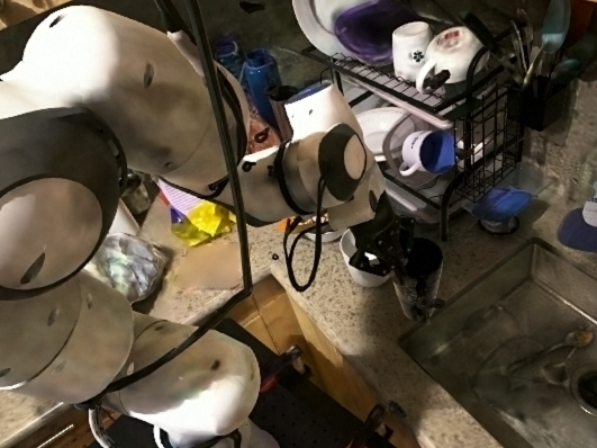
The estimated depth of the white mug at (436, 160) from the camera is 1.149 meters.
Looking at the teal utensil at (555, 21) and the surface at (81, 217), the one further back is the teal utensil at (555, 21).
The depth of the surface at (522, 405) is 0.961 meters.
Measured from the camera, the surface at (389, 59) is 1.041 meters away.
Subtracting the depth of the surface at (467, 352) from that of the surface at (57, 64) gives -0.743 meters.
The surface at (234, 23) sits 1.453 meters from the camera.
